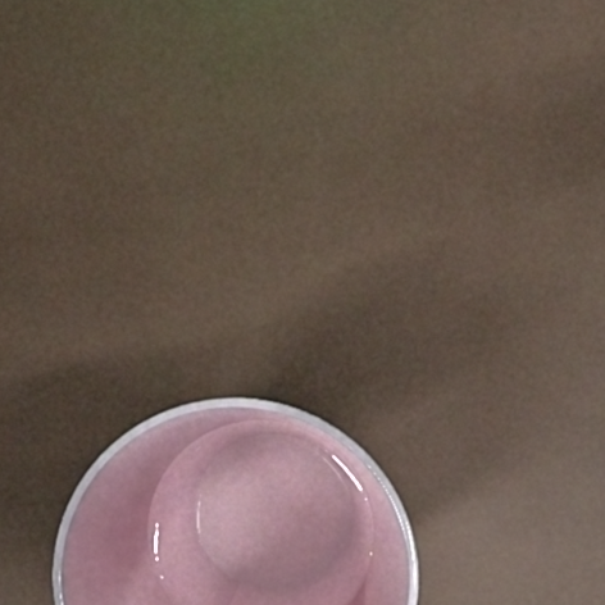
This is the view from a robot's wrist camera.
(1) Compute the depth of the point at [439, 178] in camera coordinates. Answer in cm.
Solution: Somewhere near 24.7 centimetres.
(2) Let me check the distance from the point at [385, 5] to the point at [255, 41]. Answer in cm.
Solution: 4.0 centimetres or so.
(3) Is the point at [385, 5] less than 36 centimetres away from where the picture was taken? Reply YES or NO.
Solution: YES
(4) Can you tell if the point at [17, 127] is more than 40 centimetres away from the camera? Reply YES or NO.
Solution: NO
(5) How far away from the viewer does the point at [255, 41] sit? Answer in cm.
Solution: Roughly 25.4 centimetres from the viewpoint.
